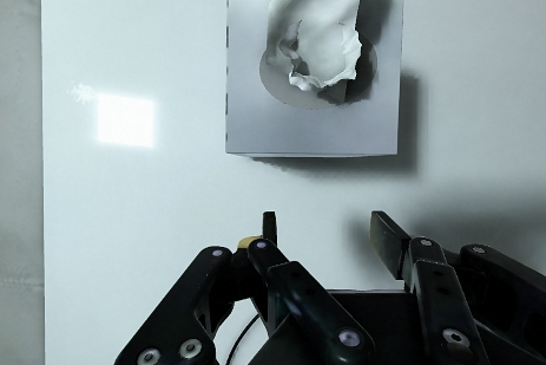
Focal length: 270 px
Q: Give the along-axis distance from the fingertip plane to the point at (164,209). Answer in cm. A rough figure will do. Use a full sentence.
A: Measured along the approach axis, the fingertips are short of the point at (164,209) by 13 centimetres.
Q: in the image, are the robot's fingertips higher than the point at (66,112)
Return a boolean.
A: False.
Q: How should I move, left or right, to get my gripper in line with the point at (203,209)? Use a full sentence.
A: For alignment with the point at (203,209), the direction of travel is left.
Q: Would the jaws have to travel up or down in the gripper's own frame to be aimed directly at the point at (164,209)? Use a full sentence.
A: To aim directly at the point at (164,209), the end effector must shift, in its own frame, down.
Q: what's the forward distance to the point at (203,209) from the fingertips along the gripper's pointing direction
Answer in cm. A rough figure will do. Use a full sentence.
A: Ignoring sideways offset, the point at (203,209) is ahead of the fingertips along the gripper's pointing direction by 13 centimetres.
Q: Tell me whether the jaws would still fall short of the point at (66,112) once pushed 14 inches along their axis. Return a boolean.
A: false
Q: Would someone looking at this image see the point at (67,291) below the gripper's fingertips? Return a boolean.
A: True.
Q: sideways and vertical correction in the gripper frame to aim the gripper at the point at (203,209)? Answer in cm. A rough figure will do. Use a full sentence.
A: To line the gripper up with the point at (203,209) in its own frame, it should move 11 centimetres left and 5 centimetres down.
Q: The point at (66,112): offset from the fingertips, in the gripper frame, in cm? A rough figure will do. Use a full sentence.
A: In the end effector's own frame, reaching the point at (66,112) takes a move of 26 centimetres left, 6 centimetres up and 15 centimetres forward.
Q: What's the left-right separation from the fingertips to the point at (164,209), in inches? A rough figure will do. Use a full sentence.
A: With respect to the gripper tips, the lateral displacement of the point at (164,209) is 6 inches left.
